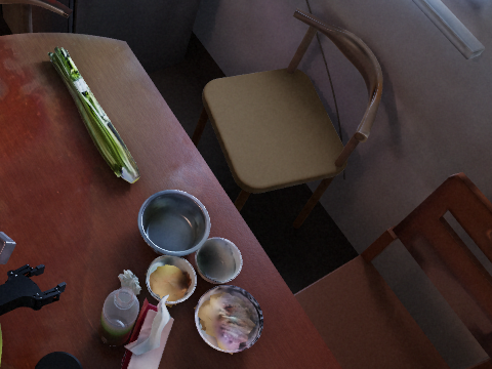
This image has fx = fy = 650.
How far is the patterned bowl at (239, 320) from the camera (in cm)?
140.1
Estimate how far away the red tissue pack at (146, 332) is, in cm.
137.6
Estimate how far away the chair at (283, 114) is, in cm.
202.3
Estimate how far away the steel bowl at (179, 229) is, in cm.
150.5
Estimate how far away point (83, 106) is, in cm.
165.4
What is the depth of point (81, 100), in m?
1.659
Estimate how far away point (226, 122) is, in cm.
213.4
